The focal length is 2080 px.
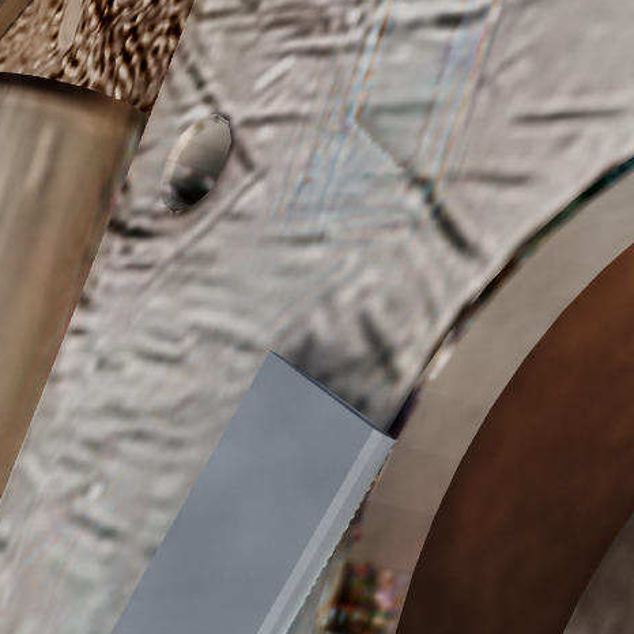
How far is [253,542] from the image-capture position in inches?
10.33

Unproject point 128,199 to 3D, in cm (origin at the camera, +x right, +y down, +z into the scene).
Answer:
(-3.0, -1.9, 32.9)

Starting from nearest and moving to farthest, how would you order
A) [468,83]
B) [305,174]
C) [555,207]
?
[555,207], [468,83], [305,174]

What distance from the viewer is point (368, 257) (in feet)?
0.902

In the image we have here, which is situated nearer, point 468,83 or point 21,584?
point 468,83

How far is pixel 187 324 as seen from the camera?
0.301m

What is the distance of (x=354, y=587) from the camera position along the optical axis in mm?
256

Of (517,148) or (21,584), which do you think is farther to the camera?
(21,584)

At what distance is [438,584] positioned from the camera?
0.923ft

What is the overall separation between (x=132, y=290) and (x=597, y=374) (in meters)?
0.075

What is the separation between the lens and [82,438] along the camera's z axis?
311 mm

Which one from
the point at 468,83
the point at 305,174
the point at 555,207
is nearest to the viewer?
the point at 555,207

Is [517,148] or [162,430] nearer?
[517,148]

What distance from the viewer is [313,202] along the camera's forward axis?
289 millimetres

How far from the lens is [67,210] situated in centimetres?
41.7

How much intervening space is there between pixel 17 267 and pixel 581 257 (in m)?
0.182

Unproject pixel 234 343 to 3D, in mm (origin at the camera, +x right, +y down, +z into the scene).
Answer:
(-11, 4, 290)

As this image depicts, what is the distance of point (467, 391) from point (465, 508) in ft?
0.090

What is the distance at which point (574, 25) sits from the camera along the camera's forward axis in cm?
26.1

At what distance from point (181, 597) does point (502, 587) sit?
4.7cm

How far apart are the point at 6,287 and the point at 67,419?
0.100 metres

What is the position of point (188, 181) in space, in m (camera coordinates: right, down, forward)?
(-0.020, -0.021, 0.325)

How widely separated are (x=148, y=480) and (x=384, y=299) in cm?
4.8
